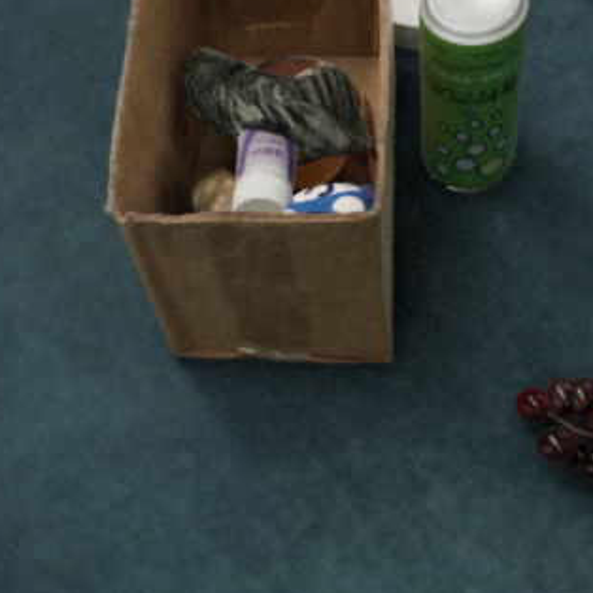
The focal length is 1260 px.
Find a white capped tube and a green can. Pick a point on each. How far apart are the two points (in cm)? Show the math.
White capped tube: pixel (254, 153), depth ~ 69.8 cm
Green can: pixel (471, 99), depth ~ 69.1 cm
Offset across the image ~ 12.3 cm
Depth offset = 69.8 - 69.1 = 0.7 cm
Total distance = sqrt(offset across the image**2 + depth offset**2) = sqrt(12.3**2 + 0.7**2) = 12.3 cm
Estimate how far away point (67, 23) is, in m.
0.886
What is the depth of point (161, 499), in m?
0.706
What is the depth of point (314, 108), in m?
0.707
